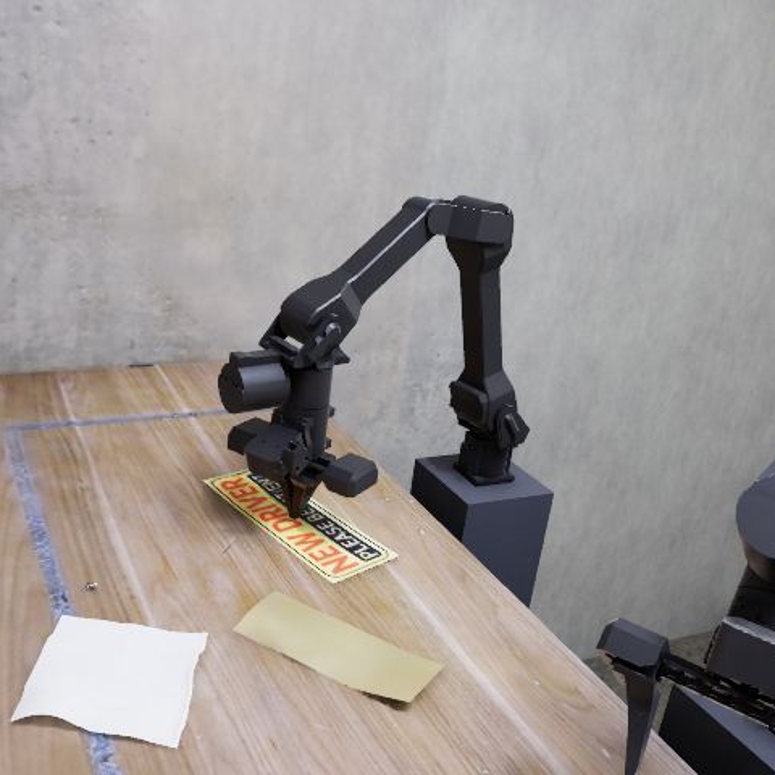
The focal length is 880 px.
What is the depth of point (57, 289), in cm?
143.3
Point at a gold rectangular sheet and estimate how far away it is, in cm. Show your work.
Location: (288, 622)
Edge pixels: (250, 610), (422, 687)
Size in pixels = √((422 − 250)² + (687 − 610)²) = 188 px
Real size ≈ 18.8 cm
Distance = focal length × real size / size in pixels = 880 × 18.8 / 188 = 88.0 cm
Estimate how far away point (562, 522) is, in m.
2.061
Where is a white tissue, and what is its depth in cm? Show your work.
Location: (97, 661)
Edge pixels: (35, 665), (191, 690)
Size in pixels = √((191 − 35)² + (690 − 665)²) = 158 px
Real size ≈ 14.5 cm
Distance = focal length × real size / size in pixels = 880 × 14.5 / 158 = 80.8 cm
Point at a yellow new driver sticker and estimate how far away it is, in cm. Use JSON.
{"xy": [326, 548], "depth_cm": 102.0}
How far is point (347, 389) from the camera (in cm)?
171.0
